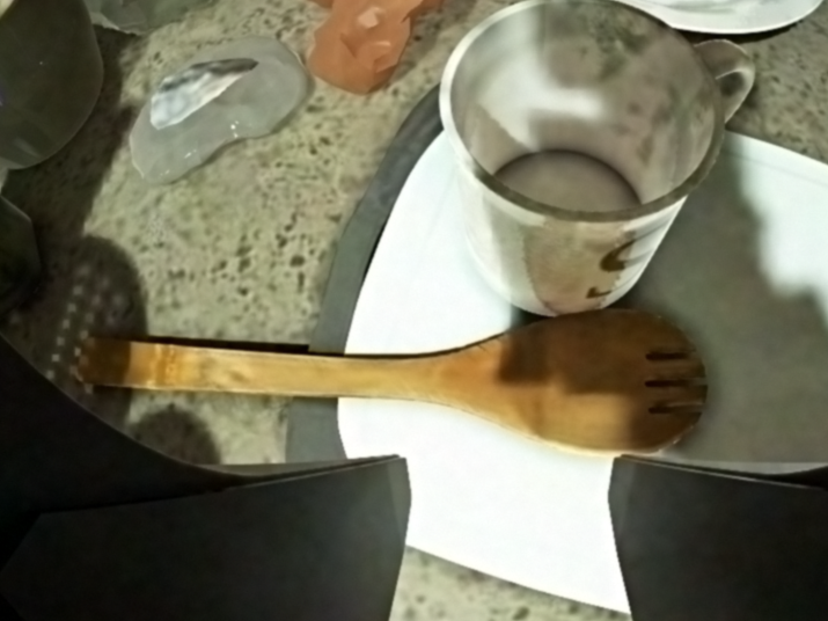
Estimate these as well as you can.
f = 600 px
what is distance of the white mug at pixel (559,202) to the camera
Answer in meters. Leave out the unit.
0.275

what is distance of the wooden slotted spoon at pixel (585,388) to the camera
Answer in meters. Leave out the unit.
0.244

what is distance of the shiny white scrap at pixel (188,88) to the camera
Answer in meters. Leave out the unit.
0.290

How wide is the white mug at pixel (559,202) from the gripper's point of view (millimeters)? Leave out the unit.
84

